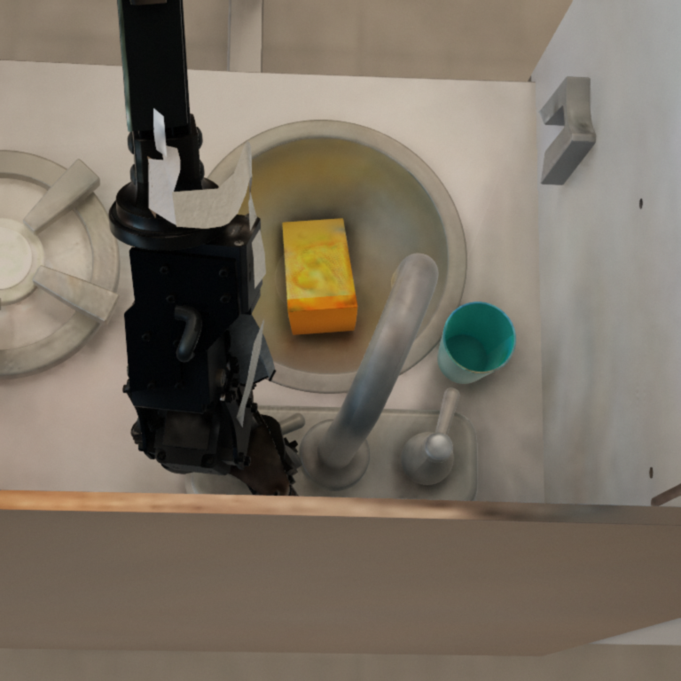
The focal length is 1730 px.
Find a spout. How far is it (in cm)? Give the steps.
Pixel: (396, 335)
Endpoints: (364, 355), (400, 371)
Size in pixels = sqrt((400 - 364)^2 + (371 - 355)^2) = 39 px
Physical size ≈ 1.9 cm
Depth = focal length * physical size / size in pixels = 1730 * 1.9 / 39 = 84.3 cm
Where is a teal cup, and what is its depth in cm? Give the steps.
Pixel: (473, 331)
Endpoints: (457, 308), (490, 374)
Size in pixels = sqrt((490 - 457)^2 + (374 - 308)^2) = 74 px
Physical size ≈ 4.0 cm
Depth = focal length * physical size / size in pixels = 1730 * 4.0 / 74 = 93.5 cm
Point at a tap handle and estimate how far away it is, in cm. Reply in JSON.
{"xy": [436, 460], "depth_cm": 90.9}
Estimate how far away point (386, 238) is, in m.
1.044
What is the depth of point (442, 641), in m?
1.292
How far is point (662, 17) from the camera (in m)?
0.771
